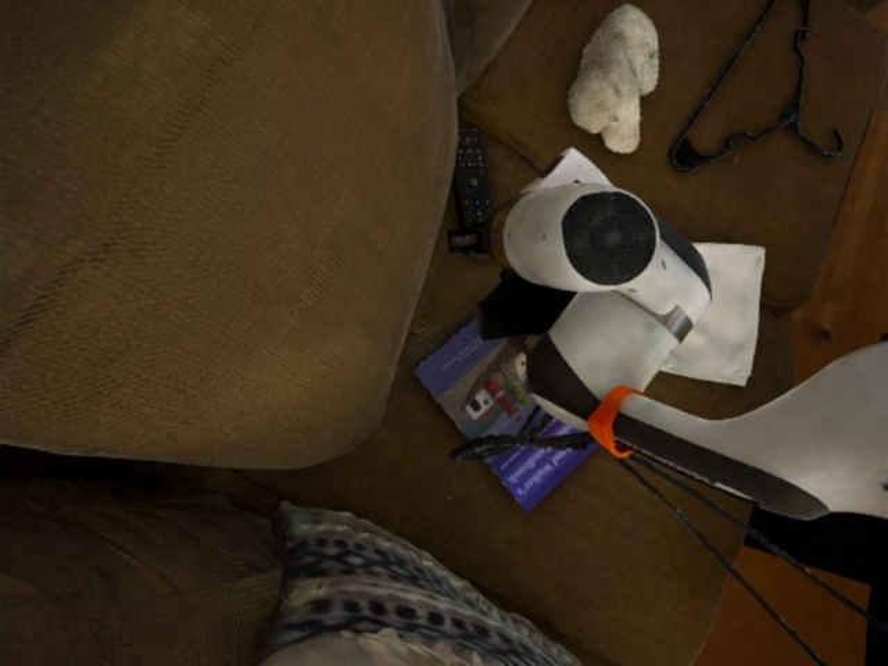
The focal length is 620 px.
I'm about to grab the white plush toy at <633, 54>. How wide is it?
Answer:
The white plush toy at <633, 54> measures 4.3 in across.
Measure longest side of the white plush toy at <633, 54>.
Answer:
In the real world, the longest dimension of the white plush toy at <633, 54> is about 6.6 in.
